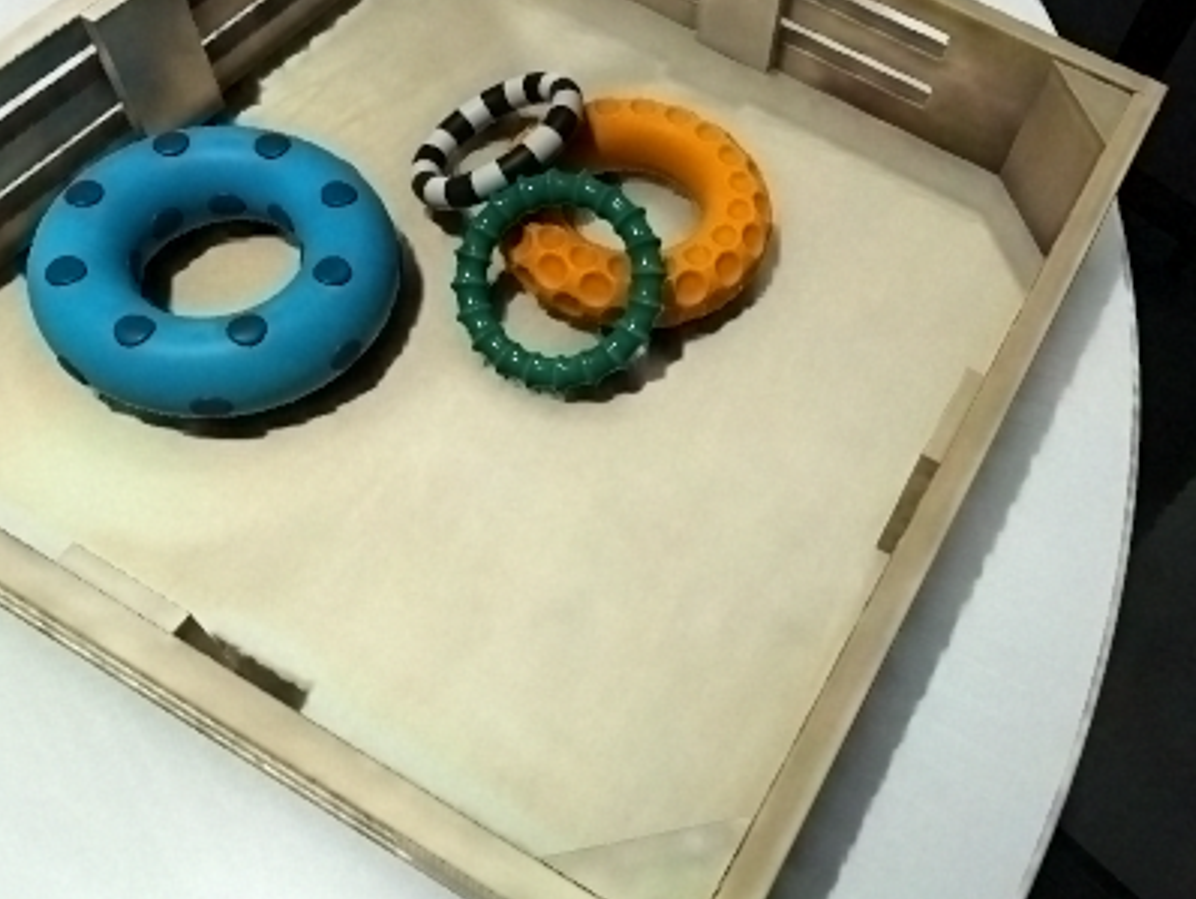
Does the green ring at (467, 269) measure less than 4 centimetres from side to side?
no

